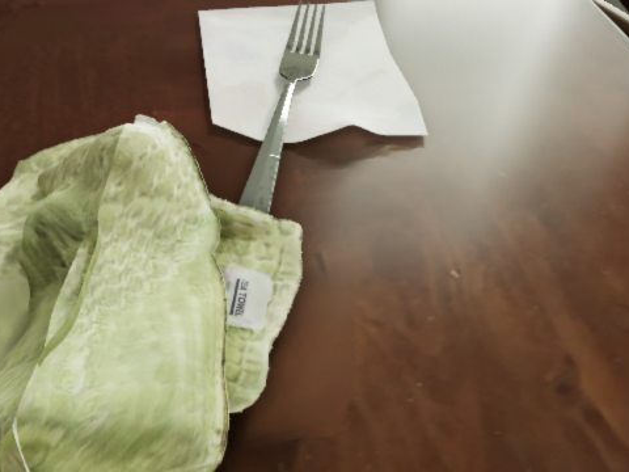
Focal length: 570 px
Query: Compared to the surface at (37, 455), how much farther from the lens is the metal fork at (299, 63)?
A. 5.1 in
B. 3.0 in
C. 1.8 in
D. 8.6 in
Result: D
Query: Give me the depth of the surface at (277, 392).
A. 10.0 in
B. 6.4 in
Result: A
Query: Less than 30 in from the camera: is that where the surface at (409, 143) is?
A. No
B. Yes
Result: B
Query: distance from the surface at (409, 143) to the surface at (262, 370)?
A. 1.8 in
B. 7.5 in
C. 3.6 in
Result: B
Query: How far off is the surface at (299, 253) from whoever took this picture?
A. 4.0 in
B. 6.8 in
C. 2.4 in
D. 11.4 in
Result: D
